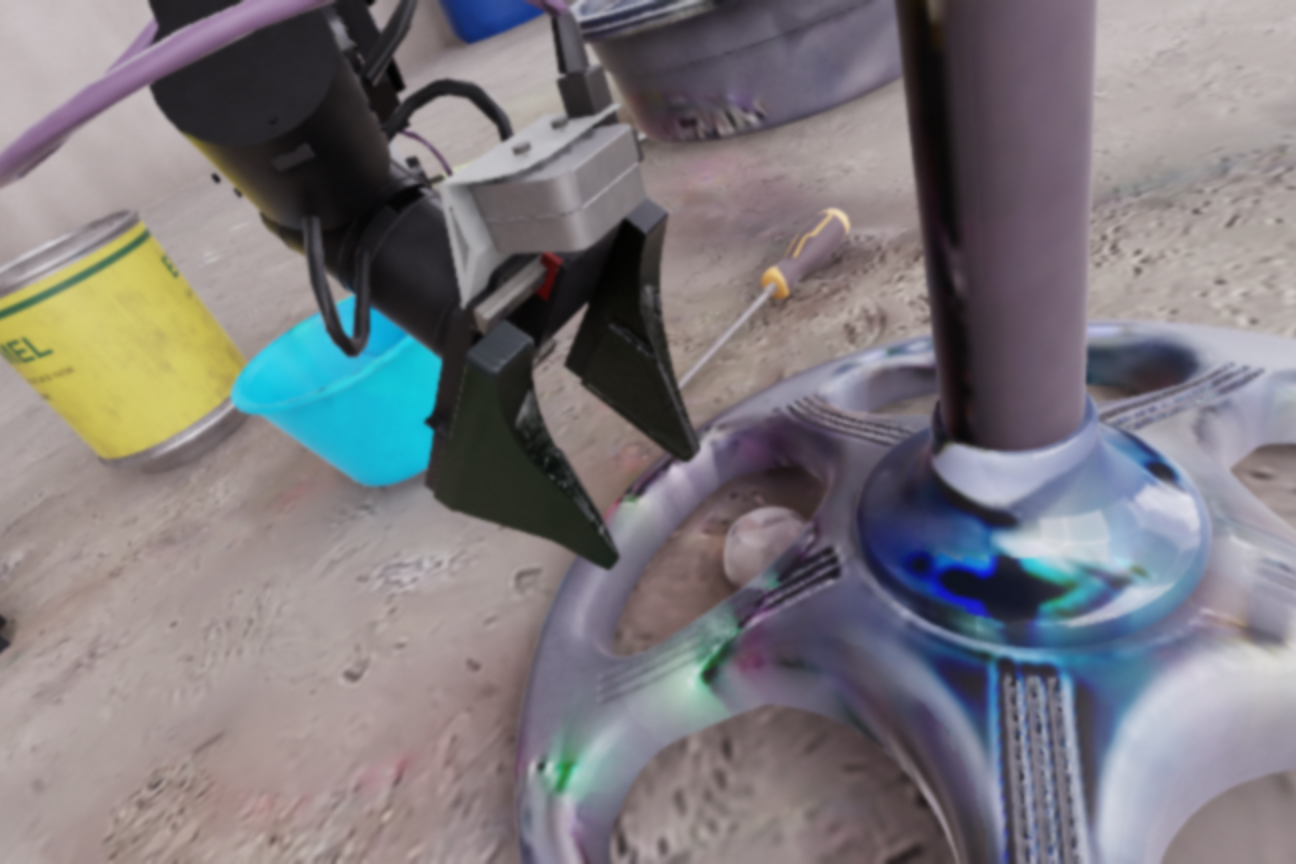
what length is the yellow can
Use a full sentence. Judging from the image, the yellow can is about 25.1 centimetres long.
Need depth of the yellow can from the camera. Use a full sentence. As far as I can tell, the yellow can is 62.7 centimetres from the camera.
